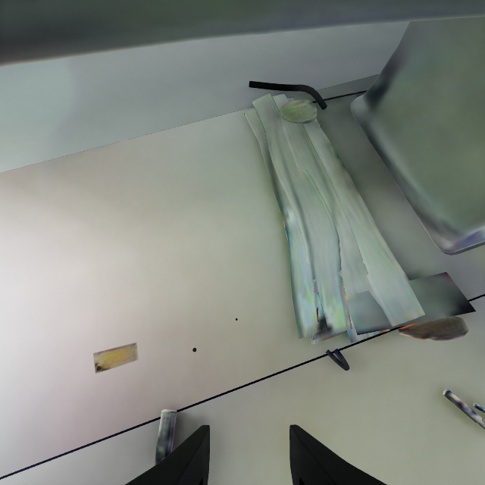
Q1. The gripper should point straight at the spot at pixel (379, 328). How far must it move in each in-plane direction?
A. 7.0 centimetres left and 2.8 centimetres up
B. 7.0 centimetres right and 2.8 centimetres up
C. 7.0 centimetres right and 2.8 centimetres down
D. 7.0 centimetres left and 2.8 centimetres down
A1. B. 7.0 centimetres right and 2.8 centimetres up

Q2. The gripper should point straight at the spot at pixel (402, 126). How far must it move in each in-plane direction?
A. 9.7 centimetres right and 14.6 centimetres up
B. 9.7 centimetres left and 14.6 centimetres down
C. 9.7 centimetres right and 14.6 centimetres down
D. 9.7 centimetres left and 14.6 centimetres up
A2. A. 9.7 centimetres right and 14.6 centimetres up

Q3. The gripper should point straight at the spot at pixel (442, 23). How far must it move in each in-plane direction?
A. 9.0 centimetres left and 17.4 centimetres up
B. 9.0 centimetres left and 17.4 centimetres down
C. 9.0 centimetres right and 17.4 centimetres down
D. 9.0 centimetres right and 17.4 centimetres up
A3. D. 9.0 centimetres right and 17.4 centimetres up

